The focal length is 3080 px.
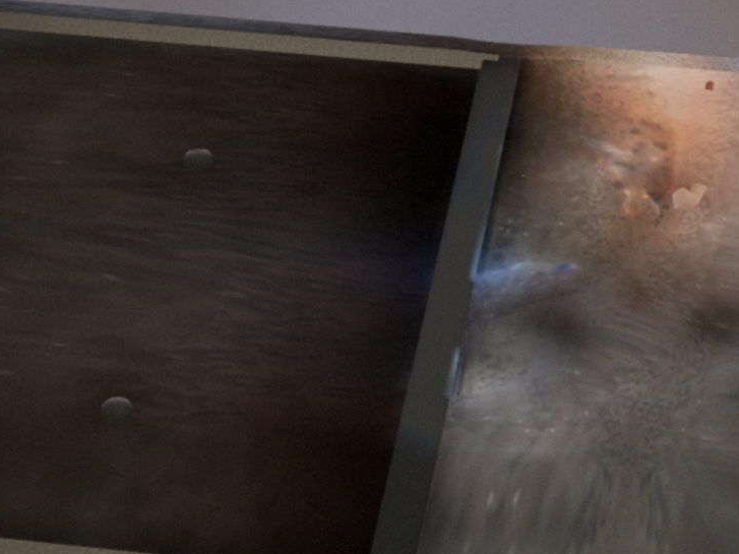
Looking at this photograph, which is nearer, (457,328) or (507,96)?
(457,328)

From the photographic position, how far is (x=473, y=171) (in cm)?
420.3

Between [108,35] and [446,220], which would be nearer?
[446,220]

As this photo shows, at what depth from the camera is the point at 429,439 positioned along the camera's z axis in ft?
12.517

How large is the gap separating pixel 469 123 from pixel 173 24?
1.590 feet

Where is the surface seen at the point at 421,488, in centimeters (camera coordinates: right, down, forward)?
(6.3, 25.8, 375.2)

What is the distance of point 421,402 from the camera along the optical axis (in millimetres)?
3866

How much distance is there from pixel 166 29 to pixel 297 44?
0.194m

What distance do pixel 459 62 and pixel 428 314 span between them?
1.753 ft

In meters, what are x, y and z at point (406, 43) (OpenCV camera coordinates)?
(0.052, -0.335, 4.414)

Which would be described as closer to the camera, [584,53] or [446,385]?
[446,385]

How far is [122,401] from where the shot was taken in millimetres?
3873

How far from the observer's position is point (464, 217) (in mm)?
4131

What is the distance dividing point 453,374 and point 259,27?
76.9 centimetres

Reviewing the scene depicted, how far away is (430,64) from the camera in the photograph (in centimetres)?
438.3

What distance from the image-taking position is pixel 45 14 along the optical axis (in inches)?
176.74

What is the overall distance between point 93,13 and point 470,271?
779 mm

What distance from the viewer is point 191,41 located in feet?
14.552

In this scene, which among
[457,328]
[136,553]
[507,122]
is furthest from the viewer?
[507,122]

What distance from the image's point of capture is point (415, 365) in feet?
12.848

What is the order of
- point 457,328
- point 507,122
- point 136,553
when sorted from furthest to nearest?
point 507,122
point 457,328
point 136,553

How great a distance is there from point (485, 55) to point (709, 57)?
31.8cm

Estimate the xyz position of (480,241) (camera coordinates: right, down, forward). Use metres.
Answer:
(0.147, -0.047, 4.093)
